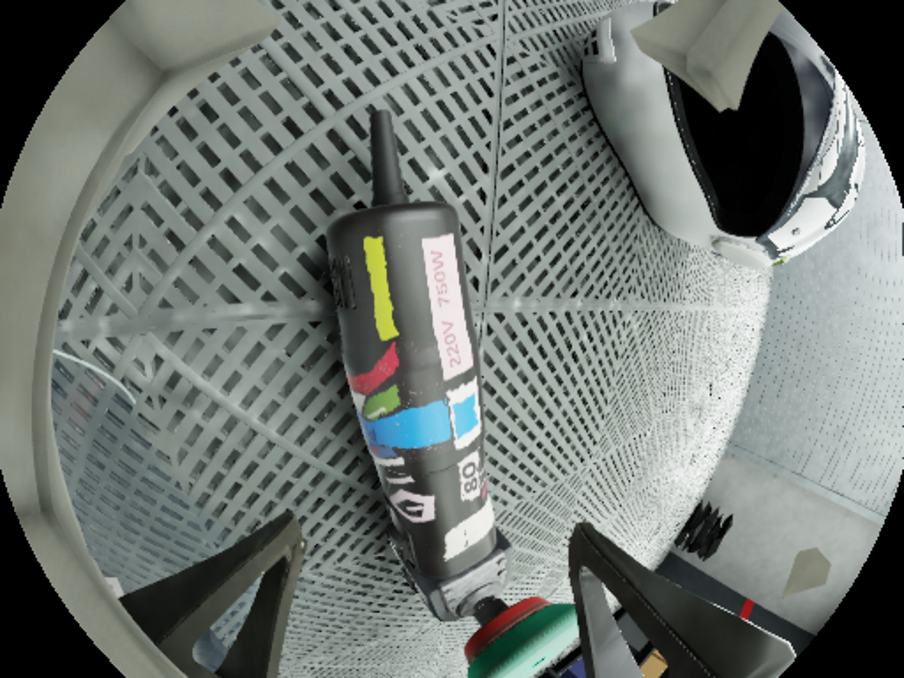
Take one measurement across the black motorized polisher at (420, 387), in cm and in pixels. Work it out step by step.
Real size ~ 5.7 cm
Edge pixels: (354, 404), (481, 373)
Size in pixels = sqrt((481 - 354)**2 + (404 - 373)**2) = 131 px
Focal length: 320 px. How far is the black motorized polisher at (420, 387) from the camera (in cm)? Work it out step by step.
Distance = focal length * real size / size in pixels = 320 * 5.7 / 131 = 13.9 cm
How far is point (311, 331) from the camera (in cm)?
15.6
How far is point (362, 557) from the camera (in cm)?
21.3
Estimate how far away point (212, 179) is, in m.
0.109
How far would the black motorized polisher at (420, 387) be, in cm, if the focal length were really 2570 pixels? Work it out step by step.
Distance = focal length * real size / size in pixels = 2570 * 5.7 / 131 = 111.8 cm
